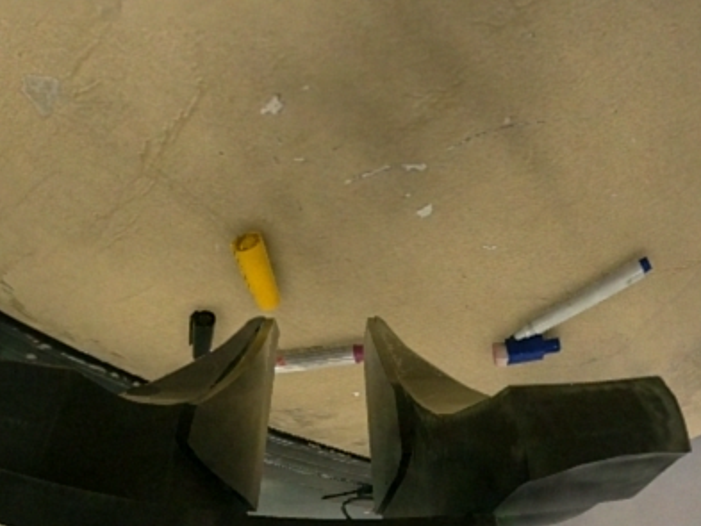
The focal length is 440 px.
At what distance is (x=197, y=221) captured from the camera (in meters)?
0.173

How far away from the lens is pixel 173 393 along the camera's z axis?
0.075 metres

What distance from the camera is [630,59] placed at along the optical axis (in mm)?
118

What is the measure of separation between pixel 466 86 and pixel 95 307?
215mm

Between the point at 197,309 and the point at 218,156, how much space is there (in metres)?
0.098

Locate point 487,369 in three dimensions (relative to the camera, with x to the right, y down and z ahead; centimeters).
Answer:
(8.8, 6.8, 27.0)

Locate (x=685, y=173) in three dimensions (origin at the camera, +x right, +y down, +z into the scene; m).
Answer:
(0.145, -0.039, 0.151)

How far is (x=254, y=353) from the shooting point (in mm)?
104

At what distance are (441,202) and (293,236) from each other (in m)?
0.061

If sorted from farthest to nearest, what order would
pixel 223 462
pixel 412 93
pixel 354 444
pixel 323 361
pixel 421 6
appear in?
pixel 354 444 > pixel 323 361 > pixel 412 93 > pixel 421 6 > pixel 223 462

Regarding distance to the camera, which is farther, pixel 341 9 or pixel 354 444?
pixel 354 444

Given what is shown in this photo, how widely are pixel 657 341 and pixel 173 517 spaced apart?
32.2 centimetres

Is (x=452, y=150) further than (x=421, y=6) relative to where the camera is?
Yes

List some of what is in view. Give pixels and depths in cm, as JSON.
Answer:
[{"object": "short white pen", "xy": [569, 305], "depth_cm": 20.7}, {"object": "blue pen cap", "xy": [523, 353], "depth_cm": 23.2}, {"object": "black pen cap", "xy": [202, 327], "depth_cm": 20.9}, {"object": "yellow pen cap", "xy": [263, 277], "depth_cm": 18.2}]

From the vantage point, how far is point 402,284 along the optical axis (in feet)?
0.669

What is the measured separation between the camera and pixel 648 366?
0.282m

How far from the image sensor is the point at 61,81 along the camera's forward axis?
120 mm

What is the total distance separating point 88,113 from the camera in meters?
0.131
